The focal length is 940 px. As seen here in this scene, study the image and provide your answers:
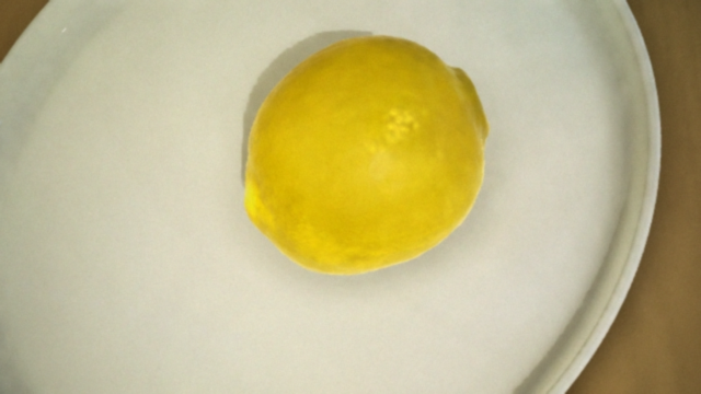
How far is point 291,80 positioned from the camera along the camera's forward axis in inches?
10.60

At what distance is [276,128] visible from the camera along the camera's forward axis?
264 mm

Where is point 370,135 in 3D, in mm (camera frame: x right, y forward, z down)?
(5, 253, -17)

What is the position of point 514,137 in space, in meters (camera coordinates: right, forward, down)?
(0.055, 0.314, -0.020)

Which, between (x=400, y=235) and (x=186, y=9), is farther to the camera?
(x=186, y=9)

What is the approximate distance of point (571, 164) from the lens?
303 mm

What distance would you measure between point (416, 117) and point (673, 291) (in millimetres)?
98

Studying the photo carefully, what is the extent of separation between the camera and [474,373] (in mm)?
284

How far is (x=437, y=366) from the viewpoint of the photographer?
0.948 feet

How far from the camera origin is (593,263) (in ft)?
0.94

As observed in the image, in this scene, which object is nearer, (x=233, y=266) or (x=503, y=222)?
(x=503, y=222)

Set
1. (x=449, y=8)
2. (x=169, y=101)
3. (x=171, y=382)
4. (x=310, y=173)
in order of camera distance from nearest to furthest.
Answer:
(x=310, y=173)
(x=171, y=382)
(x=449, y=8)
(x=169, y=101)

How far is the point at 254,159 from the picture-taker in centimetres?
27.3

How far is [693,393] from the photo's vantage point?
0.27 meters

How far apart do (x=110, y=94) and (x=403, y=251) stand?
0.17 meters

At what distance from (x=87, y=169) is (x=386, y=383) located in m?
0.15

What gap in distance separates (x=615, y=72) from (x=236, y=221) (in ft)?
0.46
